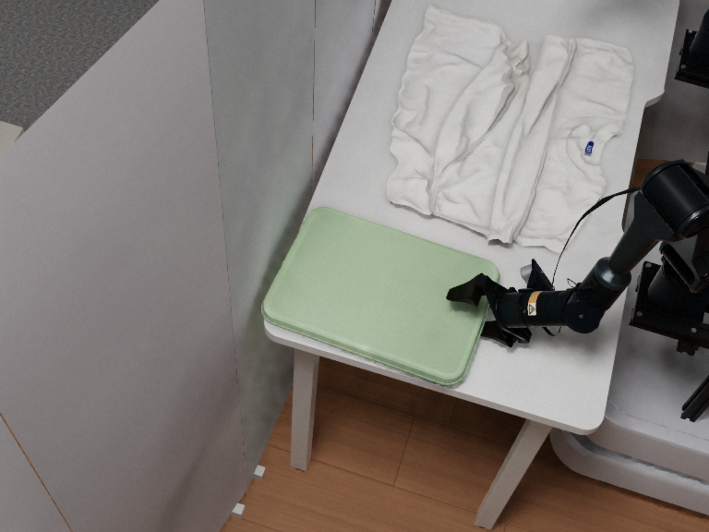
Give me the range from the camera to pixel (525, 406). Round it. 6 ft.
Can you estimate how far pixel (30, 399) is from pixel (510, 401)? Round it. 3 ft.
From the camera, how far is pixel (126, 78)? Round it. 3 ft.
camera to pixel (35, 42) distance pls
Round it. 10 ft.
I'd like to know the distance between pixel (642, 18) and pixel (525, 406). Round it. 3 ft.
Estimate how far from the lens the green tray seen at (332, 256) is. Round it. 6 ft.
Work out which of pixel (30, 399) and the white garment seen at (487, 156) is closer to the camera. Pixel (30, 399).
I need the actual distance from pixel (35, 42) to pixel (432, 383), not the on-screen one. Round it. 6 ft.
